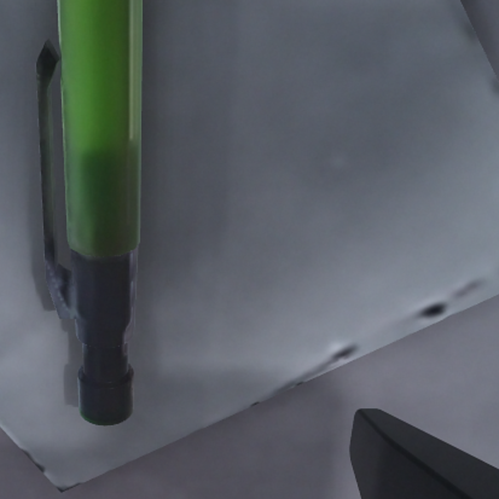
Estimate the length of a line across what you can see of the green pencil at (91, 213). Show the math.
Physical size: about 1.6 cm
Opposite edges: (42, 213), (139, 213)
Size in pixels = 139 - 42 = 97 px
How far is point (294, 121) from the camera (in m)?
0.11
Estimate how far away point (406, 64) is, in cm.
11.0
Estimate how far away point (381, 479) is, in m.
0.11
